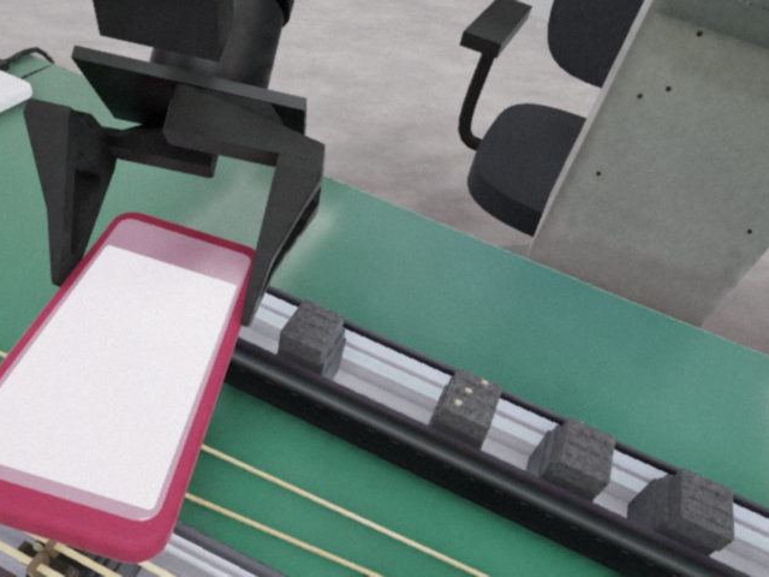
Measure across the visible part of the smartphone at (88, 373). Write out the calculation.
True size ~ 8.3 cm
Edge pixels: (12, 348), (211, 415)
Apparent size = sqrt((211 - 12)**2 + (415 - 348)**2) = 210 px
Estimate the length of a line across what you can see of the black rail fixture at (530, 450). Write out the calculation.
True size ~ 7.0 cm
Edge pixels: (501, 516), (548, 410)
Apparent size = sqrt((548 - 501)**2 + (516 - 410)**2) = 116 px
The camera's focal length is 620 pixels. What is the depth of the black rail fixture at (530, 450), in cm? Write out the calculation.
Distance from the camera = focal length * true size / apparent size = 620 * 7.0 / 116 = 37.4 cm
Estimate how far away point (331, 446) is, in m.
0.387
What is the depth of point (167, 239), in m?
0.321
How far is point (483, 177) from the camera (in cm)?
115.7
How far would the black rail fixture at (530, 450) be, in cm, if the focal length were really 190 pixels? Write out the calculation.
Distance from the camera = focal length * true size / apparent size = 190 * 7.0 / 116 = 11.5 cm
